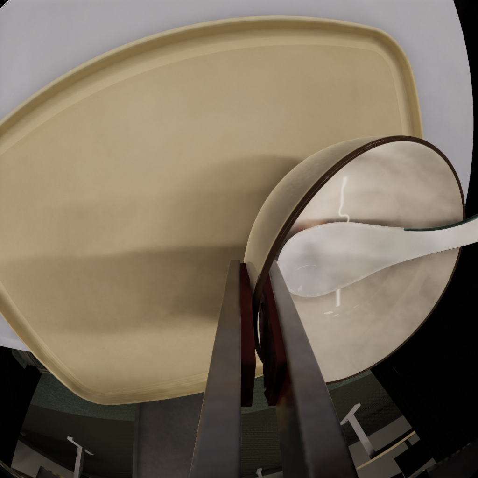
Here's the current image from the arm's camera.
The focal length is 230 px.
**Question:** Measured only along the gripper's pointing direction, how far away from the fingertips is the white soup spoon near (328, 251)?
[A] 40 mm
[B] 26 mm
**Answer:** A

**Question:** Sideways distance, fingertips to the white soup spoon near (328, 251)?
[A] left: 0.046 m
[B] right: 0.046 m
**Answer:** B

